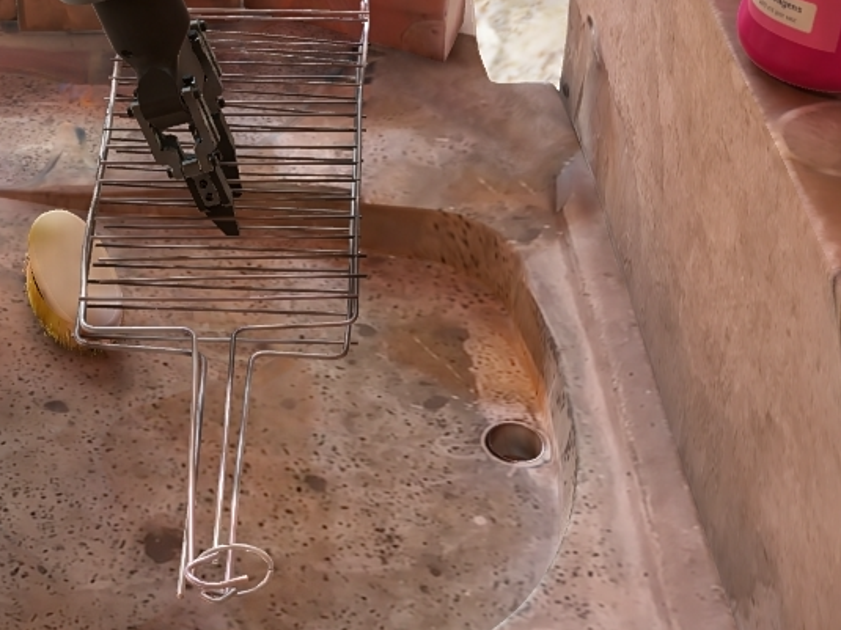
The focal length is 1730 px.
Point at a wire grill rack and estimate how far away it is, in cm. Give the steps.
Pixel: (354, 228)
Edges: (81, 256), (358, 290)
Size in pixels = √((358 - 81)² + (290 - 256)²) = 279 px
Real size ≈ 16.9 cm
Distance from the camera = focal length × real size / size in pixels = 1730 × 16.9 / 279 = 104.8 cm
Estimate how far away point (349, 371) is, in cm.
121.3
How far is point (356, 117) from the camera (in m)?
1.18
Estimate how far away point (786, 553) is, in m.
0.92
